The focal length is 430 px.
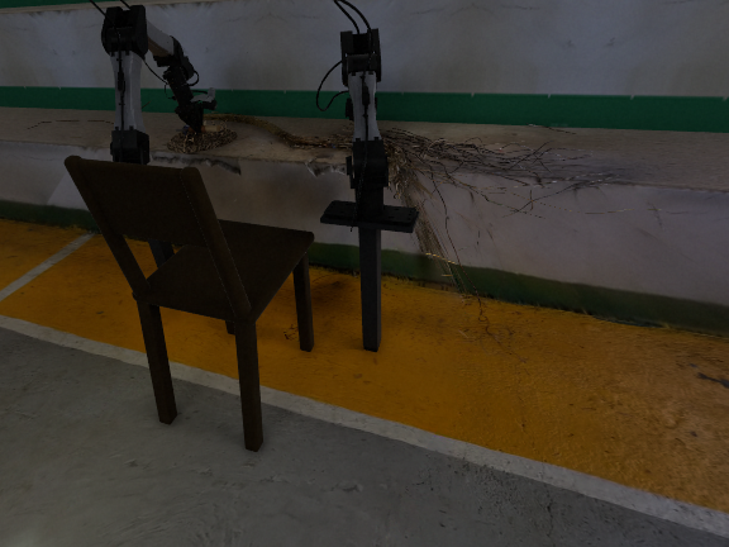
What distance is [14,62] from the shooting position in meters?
1.895

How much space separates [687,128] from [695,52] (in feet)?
0.697

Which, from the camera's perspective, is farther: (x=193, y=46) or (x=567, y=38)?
(x=193, y=46)

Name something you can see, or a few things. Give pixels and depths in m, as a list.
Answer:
- brown chair (168,207): 0.669 m

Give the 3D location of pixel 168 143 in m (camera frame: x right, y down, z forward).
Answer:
(-0.684, -0.451, 1.461)

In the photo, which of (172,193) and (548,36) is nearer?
(172,193)

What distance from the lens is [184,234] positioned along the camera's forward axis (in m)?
0.706

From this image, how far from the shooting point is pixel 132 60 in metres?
1.045

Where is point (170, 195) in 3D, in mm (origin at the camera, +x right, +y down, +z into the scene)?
(-302, -121, 650)

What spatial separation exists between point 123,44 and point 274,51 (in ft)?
2.077

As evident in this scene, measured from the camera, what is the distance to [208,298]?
849mm

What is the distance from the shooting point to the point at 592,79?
1364mm

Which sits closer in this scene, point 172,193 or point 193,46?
point 172,193

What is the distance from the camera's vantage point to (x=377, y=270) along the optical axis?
1.050 meters

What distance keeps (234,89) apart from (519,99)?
105.4cm

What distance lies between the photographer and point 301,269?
1.056m

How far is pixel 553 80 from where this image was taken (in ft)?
4.565

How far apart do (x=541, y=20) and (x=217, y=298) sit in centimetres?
122.0
